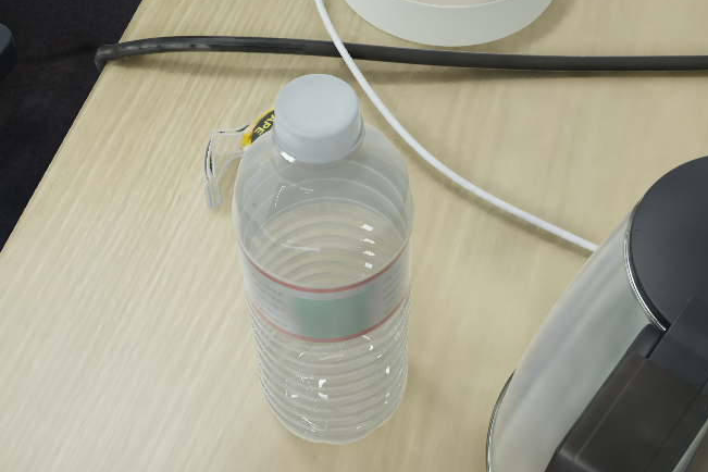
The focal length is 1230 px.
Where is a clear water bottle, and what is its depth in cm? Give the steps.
Pixel: (314, 303)
Edges: (244, 288), (411, 280)
Size in the image = √((411 - 244)² + (288 - 280)²) = 167 px
True size ≈ 6.2 cm
Depth = focal length × true size / size in the image = 1230 × 6.2 / 167 = 45.7 cm
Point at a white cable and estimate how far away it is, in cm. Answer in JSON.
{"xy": [498, 203], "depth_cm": 59.7}
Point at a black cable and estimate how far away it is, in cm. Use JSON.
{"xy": [474, 61], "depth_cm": 64.7}
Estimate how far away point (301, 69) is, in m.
0.657
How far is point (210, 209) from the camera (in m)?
0.603
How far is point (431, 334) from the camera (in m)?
0.565
